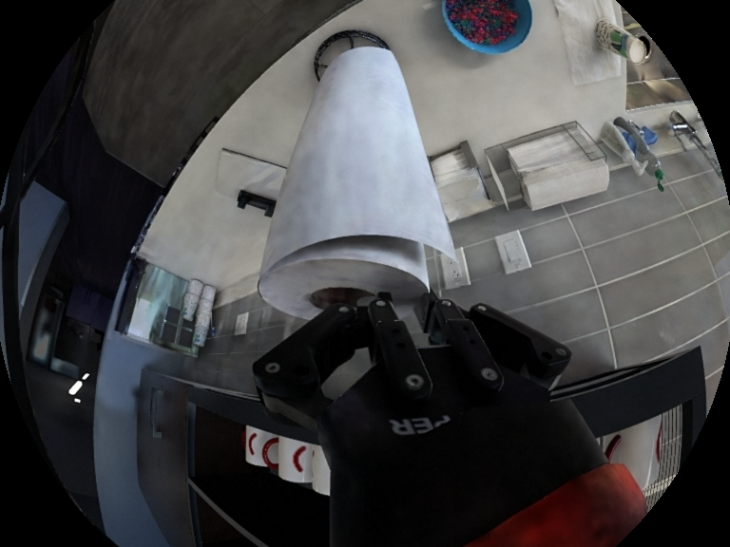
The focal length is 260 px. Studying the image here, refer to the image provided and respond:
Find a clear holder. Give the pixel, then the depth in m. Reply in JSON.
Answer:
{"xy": [508, 181], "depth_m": 0.518}

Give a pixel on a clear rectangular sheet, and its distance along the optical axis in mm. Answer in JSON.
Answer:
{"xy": [261, 183], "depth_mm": 706}

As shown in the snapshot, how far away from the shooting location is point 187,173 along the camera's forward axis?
634 mm

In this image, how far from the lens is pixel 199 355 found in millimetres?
1379

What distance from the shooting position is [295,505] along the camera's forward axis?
465 mm

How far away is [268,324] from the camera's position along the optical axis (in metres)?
1.03

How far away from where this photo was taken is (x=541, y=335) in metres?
0.10

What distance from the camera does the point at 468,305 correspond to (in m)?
0.60

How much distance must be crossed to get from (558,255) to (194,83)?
6.188 feet

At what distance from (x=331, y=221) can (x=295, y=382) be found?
0.220 ft

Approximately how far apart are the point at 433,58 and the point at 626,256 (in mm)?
633

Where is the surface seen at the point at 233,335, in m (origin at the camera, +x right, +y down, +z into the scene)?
(-0.685, 0.324, 1.184)

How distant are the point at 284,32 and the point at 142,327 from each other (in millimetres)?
1709

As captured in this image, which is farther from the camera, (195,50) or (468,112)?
(195,50)

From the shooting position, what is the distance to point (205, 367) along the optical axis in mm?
1268

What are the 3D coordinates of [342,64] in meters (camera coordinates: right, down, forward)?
(-0.023, -0.214, 0.200)

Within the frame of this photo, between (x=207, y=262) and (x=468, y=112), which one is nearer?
(x=468, y=112)

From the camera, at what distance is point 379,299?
127mm

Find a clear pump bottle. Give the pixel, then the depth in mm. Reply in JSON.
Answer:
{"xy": [612, 140], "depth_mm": 401}

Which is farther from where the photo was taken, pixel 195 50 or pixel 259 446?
pixel 195 50

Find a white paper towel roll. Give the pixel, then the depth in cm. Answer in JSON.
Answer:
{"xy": [360, 168], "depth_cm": 12.2}
